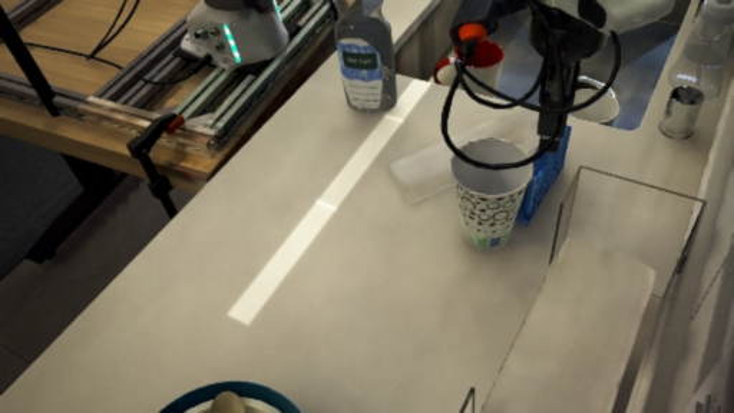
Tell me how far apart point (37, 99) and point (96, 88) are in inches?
4.34

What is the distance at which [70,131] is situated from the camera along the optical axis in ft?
3.734

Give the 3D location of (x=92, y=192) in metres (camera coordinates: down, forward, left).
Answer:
(-0.045, 1.985, 0.907)

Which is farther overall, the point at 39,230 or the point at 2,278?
the point at 39,230

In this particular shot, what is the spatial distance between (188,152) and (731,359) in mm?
945

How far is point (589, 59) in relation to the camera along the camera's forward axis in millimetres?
1213

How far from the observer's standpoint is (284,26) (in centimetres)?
122.6

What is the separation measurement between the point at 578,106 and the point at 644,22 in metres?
0.094

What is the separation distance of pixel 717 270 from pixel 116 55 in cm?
122.5

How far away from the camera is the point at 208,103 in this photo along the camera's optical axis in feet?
3.657

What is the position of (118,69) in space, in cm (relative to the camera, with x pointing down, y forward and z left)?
(-28.7, 126.2, 52.2)

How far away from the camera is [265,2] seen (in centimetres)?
110.2

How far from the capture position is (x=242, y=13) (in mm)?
1090

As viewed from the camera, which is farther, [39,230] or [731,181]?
[39,230]

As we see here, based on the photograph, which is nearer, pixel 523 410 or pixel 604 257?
pixel 523 410

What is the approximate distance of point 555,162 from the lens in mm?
734

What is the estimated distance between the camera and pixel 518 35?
1.291 metres

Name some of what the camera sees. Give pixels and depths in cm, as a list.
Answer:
- blue bowl (244,387): 55.9 cm
- dish soap bottle (373,72): 84.3 cm
- translucent soap pump bottle (697,72): 81.9 cm
